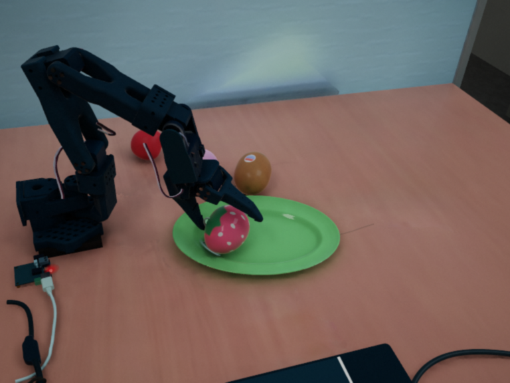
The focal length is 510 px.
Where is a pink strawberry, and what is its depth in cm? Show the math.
Position in the image: (232, 231)
Endpoints: (210, 214), (237, 248)
Size in pixels = sqrt((237 - 210)^2 + (248 - 214)^2) = 43 px
Physical size: about 5.7 cm
Depth = focal length * physical size / size in pixels = 510 * 5.7 / 43 = 67.6 cm
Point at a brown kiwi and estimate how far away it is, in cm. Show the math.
Position in the image: (254, 174)
Endpoints: (245, 194), (259, 152)
Size in pixels = sqrt((259 - 245)^2 + (194 - 152)^2) = 44 px
Physical size: about 7.1 cm
Depth = focal length * physical size / size in pixels = 510 * 7.1 / 44 = 82.3 cm
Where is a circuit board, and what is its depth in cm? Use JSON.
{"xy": [39, 266], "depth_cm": 64.3}
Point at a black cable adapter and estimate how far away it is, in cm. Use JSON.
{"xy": [28, 348], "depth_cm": 54.3}
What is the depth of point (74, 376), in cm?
53.1
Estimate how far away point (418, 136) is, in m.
0.969
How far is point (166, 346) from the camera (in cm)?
56.6
